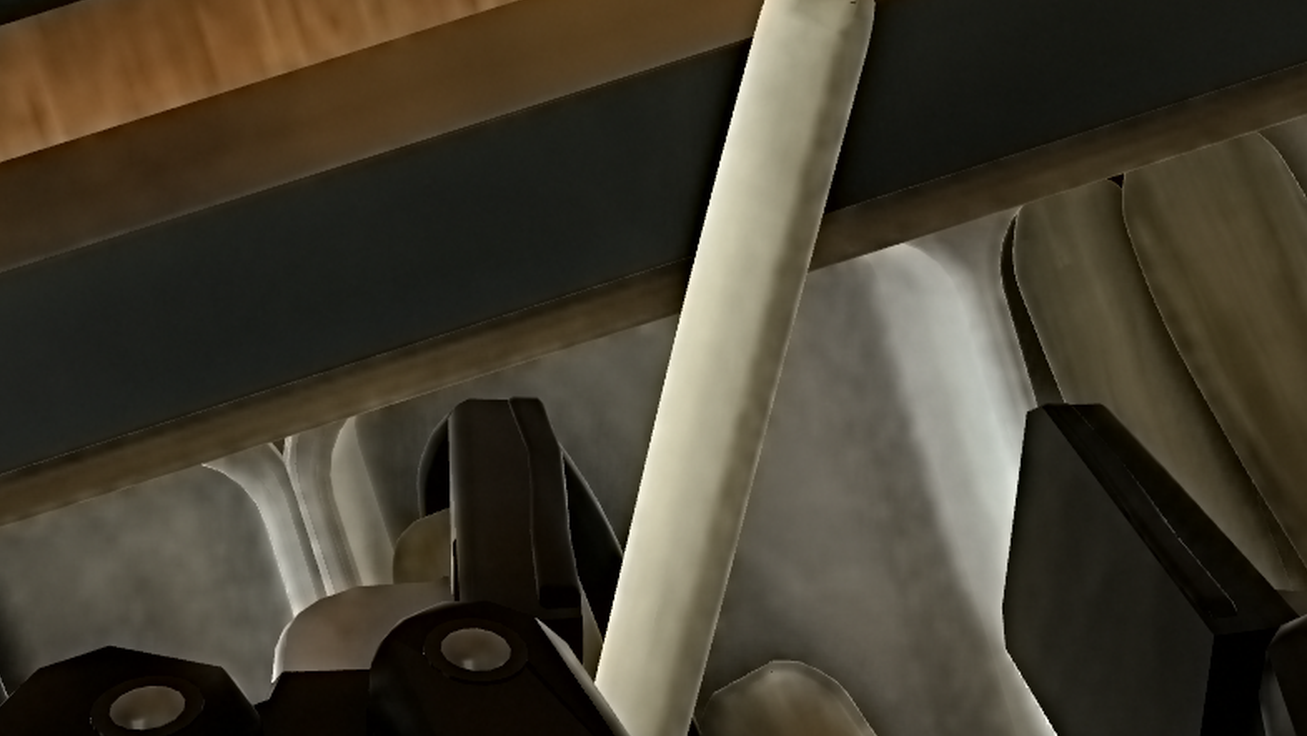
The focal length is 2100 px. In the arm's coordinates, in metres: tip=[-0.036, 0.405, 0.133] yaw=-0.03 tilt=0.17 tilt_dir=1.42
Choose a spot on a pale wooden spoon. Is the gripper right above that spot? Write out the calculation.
Pale wooden spoon: pixel (740, 290)
Where the gripper would land: (697, 411)
Gap right in the picture ≈ 0.003 m
Gap up in the picture ≈ 0.012 m
Picture right, in the arm's axes = (cos(yaw), sin(yaw)) = (cos(-0.03), sin(-0.03)) = (1.000, -0.030)
Picture up, in the arm's axes = (-sin(yaw), cos(yaw)) = (0.030, 1.000)
Move = gap right * picture right + gap up * picture up = 0.003 * (1.000, -0.030) + 0.012 * (0.030, 1.000) = (0.003, 0.012) m
Target = tip + move = (-0.036, 0.405) + (0.003, 0.012) = (-0.033, 0.417) m
Distance to move = sqrt(0.003^2 + 0.012^2) = 0.012 m
Lined up (within 0.02 m)? 0.012 < 0.02, so yes
